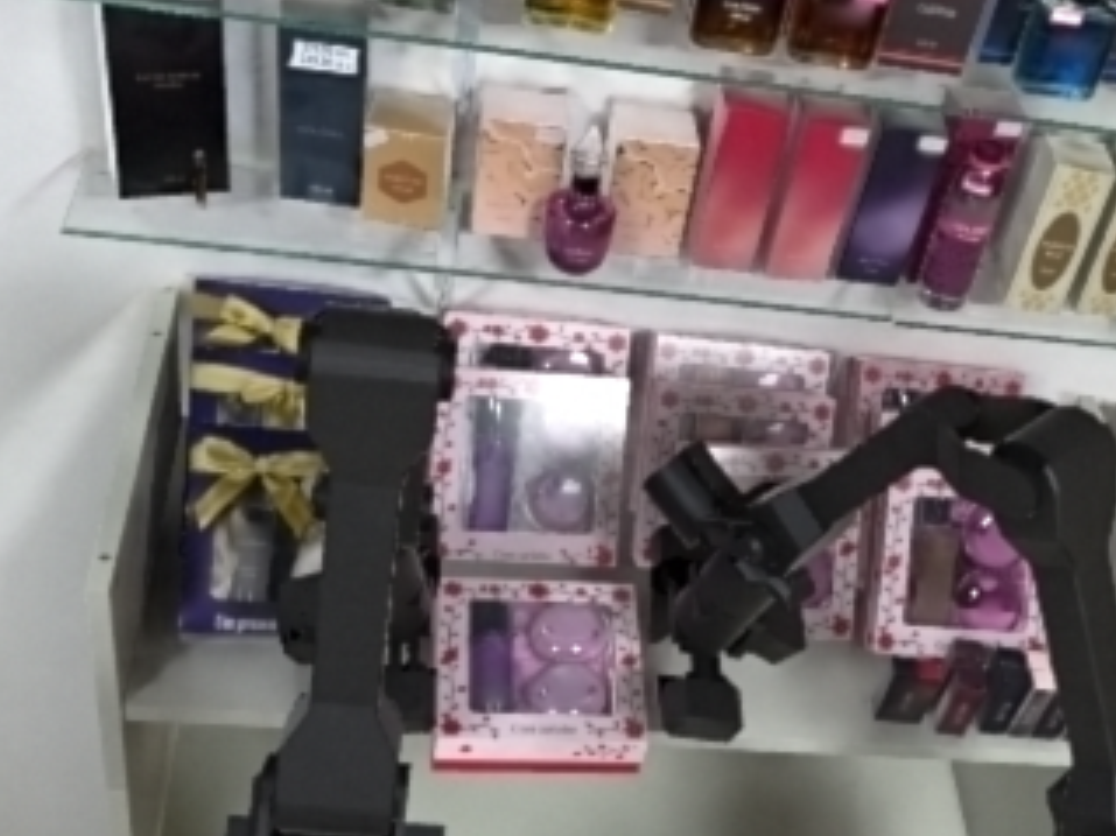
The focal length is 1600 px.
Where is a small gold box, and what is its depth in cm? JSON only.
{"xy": [397, 166], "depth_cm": 127.2}
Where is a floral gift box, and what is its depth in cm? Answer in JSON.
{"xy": [561, 676], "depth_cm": 131.0}
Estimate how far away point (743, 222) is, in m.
1.331
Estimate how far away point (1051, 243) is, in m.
1.372
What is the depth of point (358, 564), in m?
0.881
